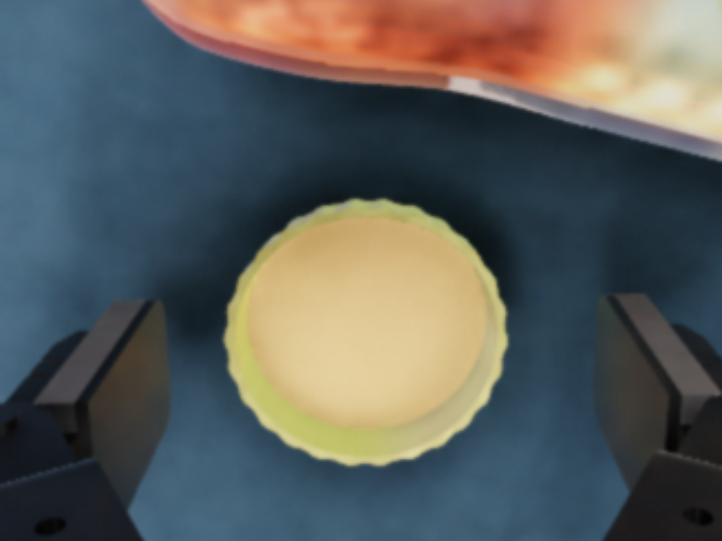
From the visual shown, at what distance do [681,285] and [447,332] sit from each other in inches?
1.71

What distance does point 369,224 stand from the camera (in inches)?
6.26

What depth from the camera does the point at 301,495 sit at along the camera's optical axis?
0.181 meters

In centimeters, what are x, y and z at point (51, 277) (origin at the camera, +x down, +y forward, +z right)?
(0.1, 16.7, -5.5)

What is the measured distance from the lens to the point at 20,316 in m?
0.170

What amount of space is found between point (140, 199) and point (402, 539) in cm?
8.3

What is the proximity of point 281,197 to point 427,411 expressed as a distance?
4.8 cm

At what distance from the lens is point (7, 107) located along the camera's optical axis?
157mm

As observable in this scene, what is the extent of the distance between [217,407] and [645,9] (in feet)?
0.368

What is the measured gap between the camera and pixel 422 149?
15.8cm

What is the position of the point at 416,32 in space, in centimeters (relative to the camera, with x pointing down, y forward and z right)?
(-2.6, 9.9, 0.6)

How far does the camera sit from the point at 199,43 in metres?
0.111

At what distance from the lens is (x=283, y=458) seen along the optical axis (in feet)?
0.585

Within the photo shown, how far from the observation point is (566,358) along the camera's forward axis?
0.559 ft

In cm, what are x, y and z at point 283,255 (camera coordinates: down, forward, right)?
(-0.3, 16.1, -1.3)

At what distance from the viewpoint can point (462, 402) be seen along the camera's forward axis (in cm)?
16.5
